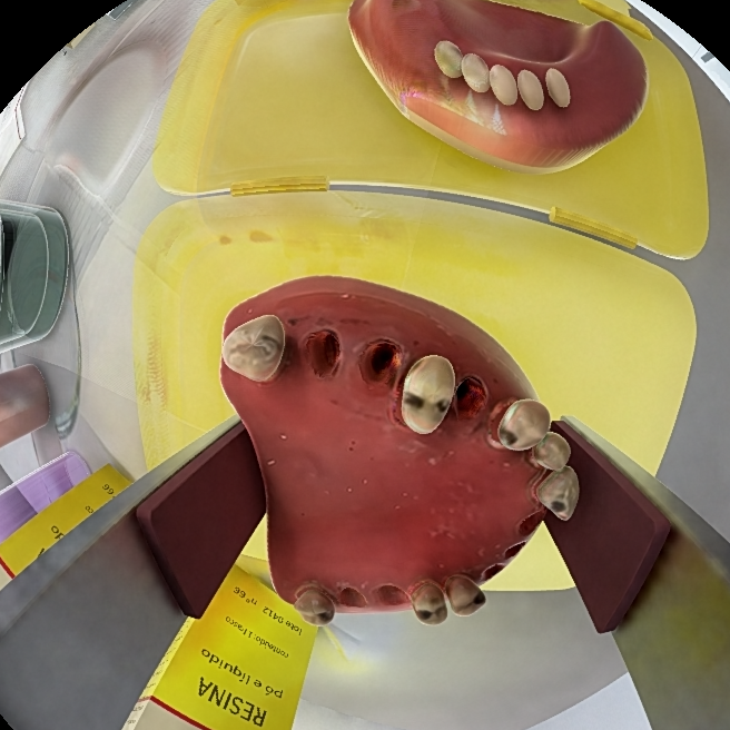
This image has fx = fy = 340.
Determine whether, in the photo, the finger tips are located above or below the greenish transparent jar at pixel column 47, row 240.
In the photo, the finger tips are below the greenish transparent jar at pixel column 47, row 240.
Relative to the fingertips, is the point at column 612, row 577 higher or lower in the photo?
The point at column 612, row 577 is lower in the photo.
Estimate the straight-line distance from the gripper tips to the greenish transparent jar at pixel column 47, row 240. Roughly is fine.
The greenish transparent jar at pixel column 47, row 240 is located 17 cm from the end effector's fingertips.
